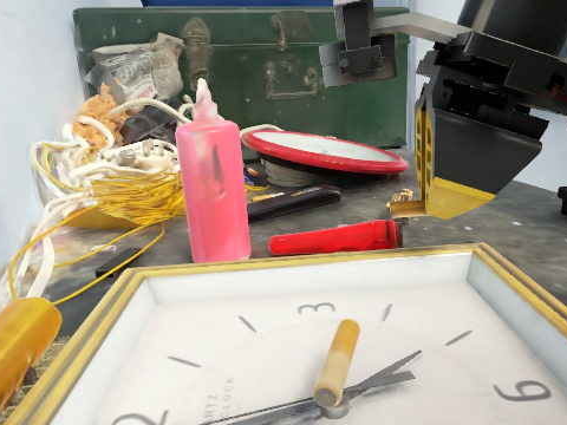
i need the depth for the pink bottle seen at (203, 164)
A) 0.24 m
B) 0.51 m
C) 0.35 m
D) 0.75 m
C) 0.35 m
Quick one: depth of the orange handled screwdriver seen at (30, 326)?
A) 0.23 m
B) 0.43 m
A) 0.23 m
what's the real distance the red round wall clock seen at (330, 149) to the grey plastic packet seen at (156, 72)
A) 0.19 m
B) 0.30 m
B) 0.30 m
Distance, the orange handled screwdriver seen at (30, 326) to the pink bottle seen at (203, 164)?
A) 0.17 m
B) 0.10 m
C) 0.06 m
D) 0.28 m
A) 0.17 m
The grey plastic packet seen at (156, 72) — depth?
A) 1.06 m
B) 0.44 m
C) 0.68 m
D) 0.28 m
C) 0.68 m
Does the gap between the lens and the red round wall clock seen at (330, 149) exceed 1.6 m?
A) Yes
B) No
B) No
